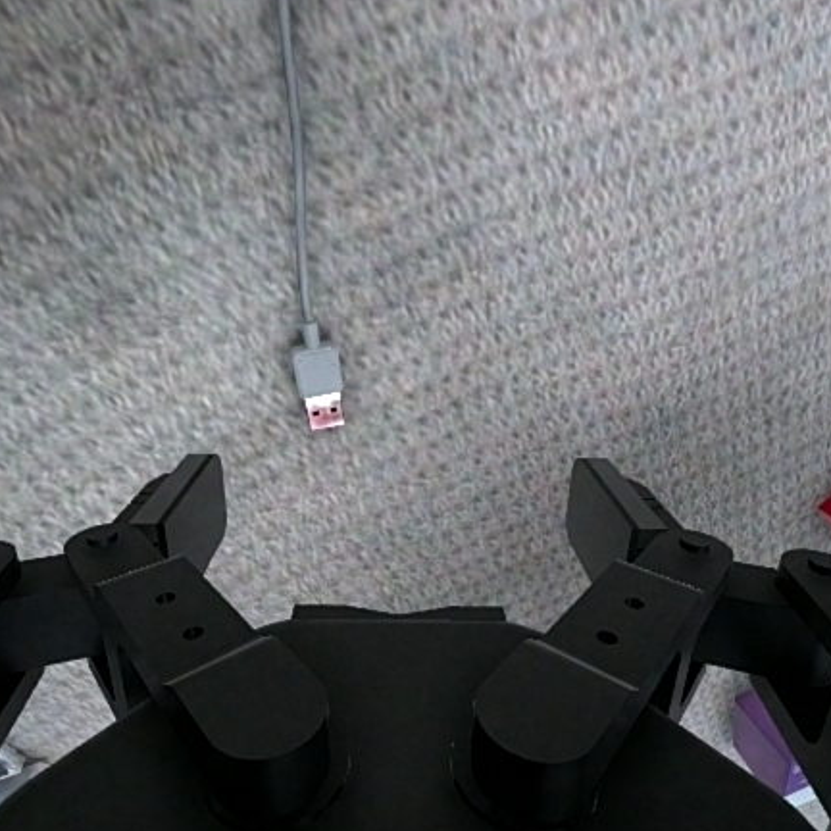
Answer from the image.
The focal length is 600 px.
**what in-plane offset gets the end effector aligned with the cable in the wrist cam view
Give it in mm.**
left: 28 and up: 45

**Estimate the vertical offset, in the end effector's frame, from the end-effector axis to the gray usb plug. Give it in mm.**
up: 9

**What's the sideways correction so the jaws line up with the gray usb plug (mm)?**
left: 24

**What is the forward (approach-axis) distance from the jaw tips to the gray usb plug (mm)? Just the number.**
48

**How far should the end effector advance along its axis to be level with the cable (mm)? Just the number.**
44

